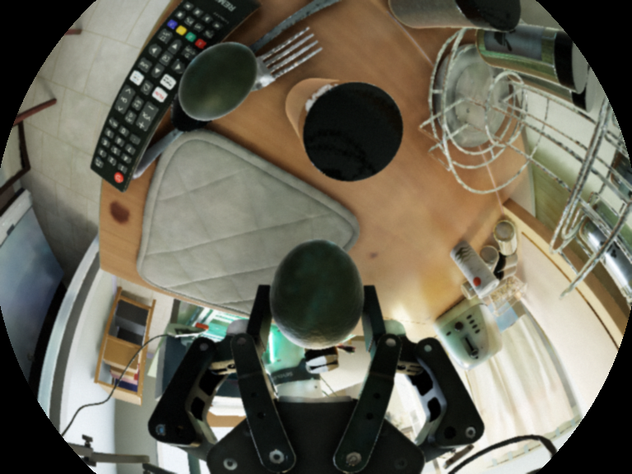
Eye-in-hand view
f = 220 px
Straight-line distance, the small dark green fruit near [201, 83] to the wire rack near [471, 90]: 22 centimetres.
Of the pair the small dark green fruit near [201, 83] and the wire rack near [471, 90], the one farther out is the wire rack.
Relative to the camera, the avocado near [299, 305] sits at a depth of 10 centimetres.
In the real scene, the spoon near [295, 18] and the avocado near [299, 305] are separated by 17 centimetres, point to point.
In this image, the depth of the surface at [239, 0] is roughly 7 centimetres.
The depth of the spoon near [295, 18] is 9 centimetres.
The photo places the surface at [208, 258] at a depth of 22 centimetres.
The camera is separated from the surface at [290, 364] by 46 centimetres.
